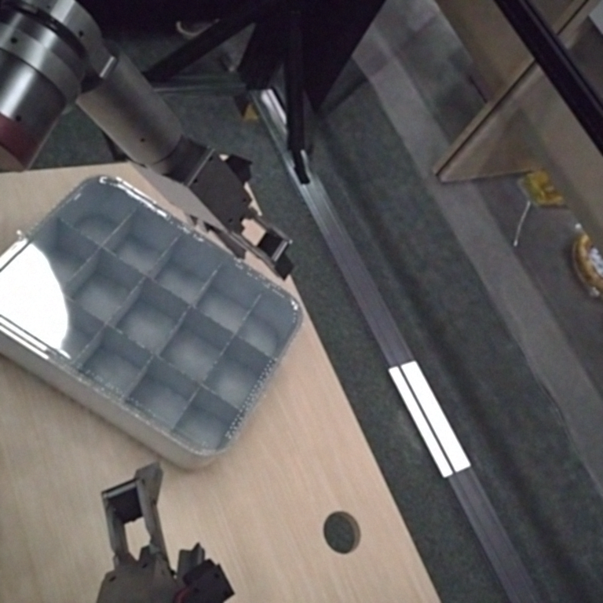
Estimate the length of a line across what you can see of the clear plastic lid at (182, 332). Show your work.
Real size ≈ 32.2 cm
Opposite edges: (19, 227), (273, 391)
Apparent size = sqrt((273 - 19)^2 + (391 - 227)^2) = 302 px
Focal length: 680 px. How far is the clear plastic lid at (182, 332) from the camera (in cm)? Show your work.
Depth = focal length * real size / apparent size = 680 * 32.2 / 302 = 72.5 cm
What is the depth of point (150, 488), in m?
0.52
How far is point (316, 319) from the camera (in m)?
1.68
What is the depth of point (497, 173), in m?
2.24
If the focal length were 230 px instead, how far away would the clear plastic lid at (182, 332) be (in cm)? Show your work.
Depth = focal length * real size / apparent size = 230 * 32.2 / 302 = 24.5 cm
